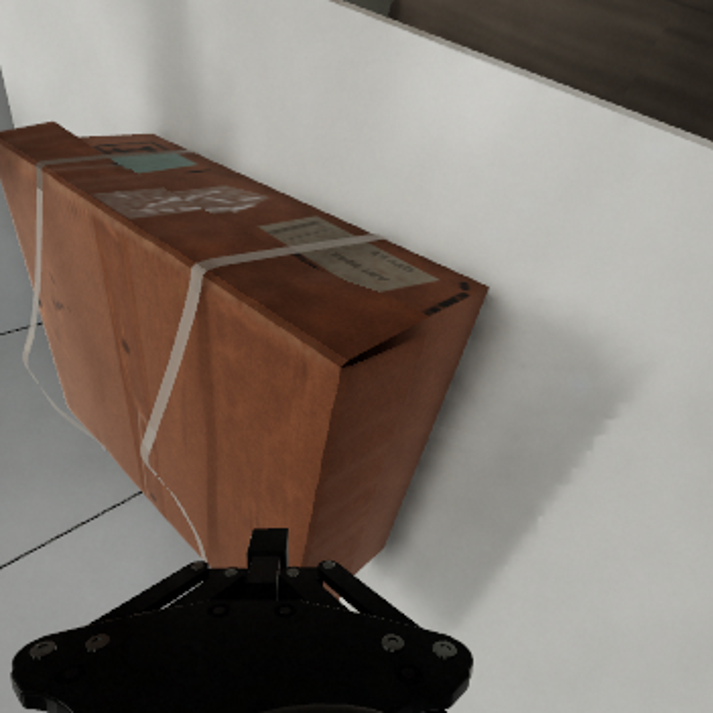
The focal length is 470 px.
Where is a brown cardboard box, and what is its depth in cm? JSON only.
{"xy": [220, 340], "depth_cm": 25.2}
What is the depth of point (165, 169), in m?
0.376
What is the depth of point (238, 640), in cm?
9.6
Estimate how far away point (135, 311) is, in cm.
31.2
